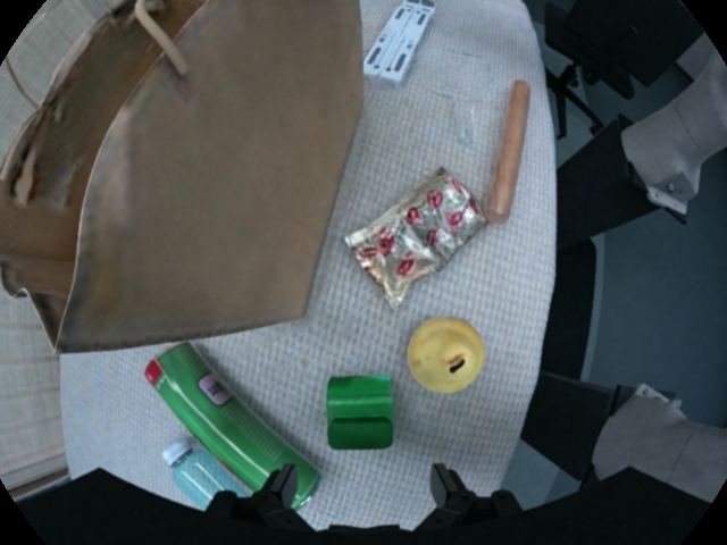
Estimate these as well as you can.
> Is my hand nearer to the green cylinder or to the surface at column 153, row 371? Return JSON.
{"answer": "green cylinder"}
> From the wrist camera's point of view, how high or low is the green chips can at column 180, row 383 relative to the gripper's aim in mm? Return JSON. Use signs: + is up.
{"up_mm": 33}
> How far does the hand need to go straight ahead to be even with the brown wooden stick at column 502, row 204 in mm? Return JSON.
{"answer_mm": 100}
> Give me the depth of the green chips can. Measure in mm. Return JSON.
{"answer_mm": 227}
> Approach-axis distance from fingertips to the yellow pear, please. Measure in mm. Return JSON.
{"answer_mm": 43}
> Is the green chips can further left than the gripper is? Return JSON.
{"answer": true}
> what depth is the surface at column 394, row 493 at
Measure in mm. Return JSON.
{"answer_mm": 268}
